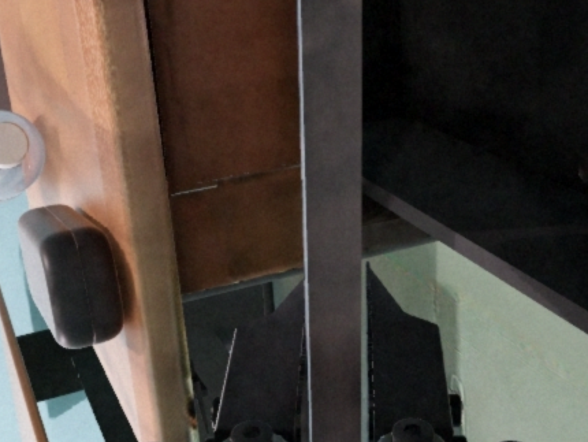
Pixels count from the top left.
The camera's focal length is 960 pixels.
Query: Is the spot at (x=316, y=62) in front of the black glasses case near (x=64, y=289), as seen from the camera? Answer in JSON.
Result: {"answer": true}
Query: Please determine how far apart the spot at (x=226, y=28) and the spot at (x=533, y=351) are. Use cm. Answer in JSON.
Result: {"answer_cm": 114.4}
Query: Which of the two, the spot at (x=338, y=323) or the spot at (x=490, y=381), is further from the camera? Answer in JSON.
Result: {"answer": "spot at (x=490, y=381)"}
Query: the depth at the spot at (x=330, y=371) (cm)? Answer in JSON.
Result: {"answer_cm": 15.4}
Query: Compute the depth of the spot at (x=226, y=28) in camera coordinates. Use cm. Answer in JSON.
Result: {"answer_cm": 47.4}
